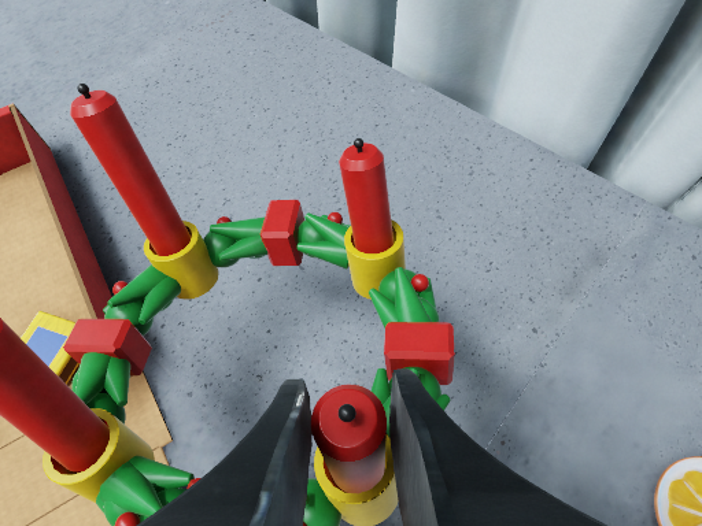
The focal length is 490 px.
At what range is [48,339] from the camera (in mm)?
272

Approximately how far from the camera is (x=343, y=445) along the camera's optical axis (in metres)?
0.097

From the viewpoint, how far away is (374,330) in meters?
0.288

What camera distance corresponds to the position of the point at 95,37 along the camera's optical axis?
0.424m

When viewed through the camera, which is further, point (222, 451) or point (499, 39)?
point (499, 39)

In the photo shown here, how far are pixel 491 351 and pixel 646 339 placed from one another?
90 millimetres

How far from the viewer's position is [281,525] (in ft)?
0.246

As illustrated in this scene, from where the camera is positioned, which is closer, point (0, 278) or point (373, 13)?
point (0, 278)

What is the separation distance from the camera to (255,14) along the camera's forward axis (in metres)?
0.433

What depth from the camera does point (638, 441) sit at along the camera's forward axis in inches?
10.02

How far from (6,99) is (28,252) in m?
0.159

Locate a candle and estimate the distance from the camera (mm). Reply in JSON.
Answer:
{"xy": [333, 419], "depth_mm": 100}

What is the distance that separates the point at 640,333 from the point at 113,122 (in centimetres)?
28.8

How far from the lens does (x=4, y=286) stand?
305 mm

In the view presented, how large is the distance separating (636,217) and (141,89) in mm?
378

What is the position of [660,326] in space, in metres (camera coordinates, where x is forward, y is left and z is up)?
(0.284, -0.180, -0.037)

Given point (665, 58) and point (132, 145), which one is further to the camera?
point (665, 58)

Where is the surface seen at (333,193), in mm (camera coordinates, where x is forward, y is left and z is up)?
(337, 12, 48)
